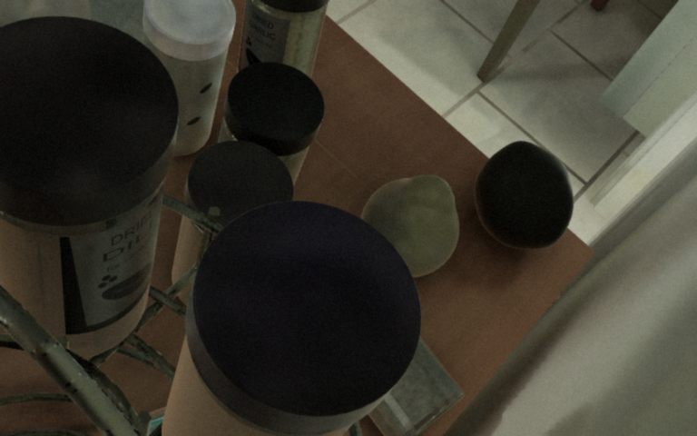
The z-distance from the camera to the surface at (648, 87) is 174 cm.
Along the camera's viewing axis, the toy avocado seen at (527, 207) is 42 cm out.
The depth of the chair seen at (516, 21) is 164 cm.
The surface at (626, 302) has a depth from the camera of 35 cm.
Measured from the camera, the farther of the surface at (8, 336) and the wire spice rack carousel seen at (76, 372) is the surface at (8, 336).
